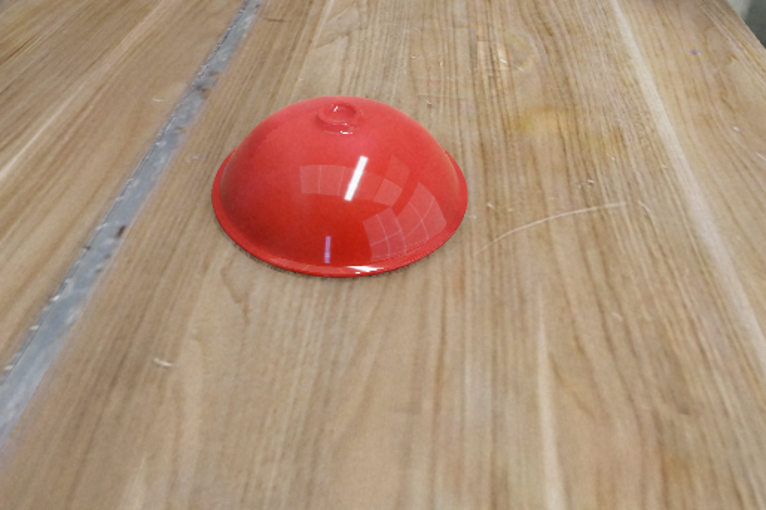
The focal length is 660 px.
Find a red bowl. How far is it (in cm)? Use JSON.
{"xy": [311, 214], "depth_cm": 36.6}
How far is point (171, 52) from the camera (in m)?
0.59
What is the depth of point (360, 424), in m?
0.29
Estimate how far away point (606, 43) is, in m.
0.59
